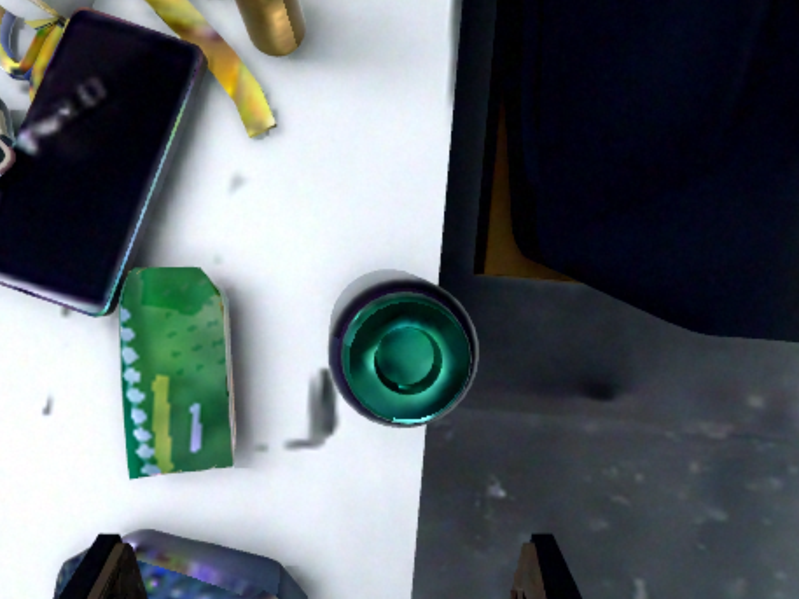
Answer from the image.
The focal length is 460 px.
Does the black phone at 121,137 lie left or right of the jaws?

Left

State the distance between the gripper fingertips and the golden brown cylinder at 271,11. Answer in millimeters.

About 236 millimeters

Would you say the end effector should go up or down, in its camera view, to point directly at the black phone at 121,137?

Up

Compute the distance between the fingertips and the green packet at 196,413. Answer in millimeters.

About 159 millimeters

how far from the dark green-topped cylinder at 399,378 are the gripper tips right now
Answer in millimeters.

About 76 millimeters

